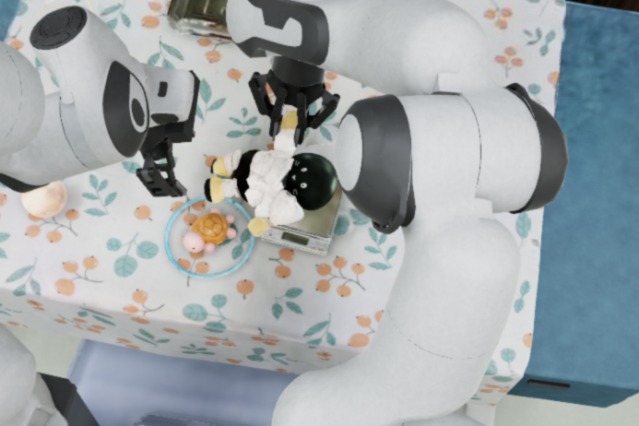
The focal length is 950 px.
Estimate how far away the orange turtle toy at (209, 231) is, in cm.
143.3
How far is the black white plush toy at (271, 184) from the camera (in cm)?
139.2
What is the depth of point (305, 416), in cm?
94.4
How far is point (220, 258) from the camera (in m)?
1.428
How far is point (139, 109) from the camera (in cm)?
107.9
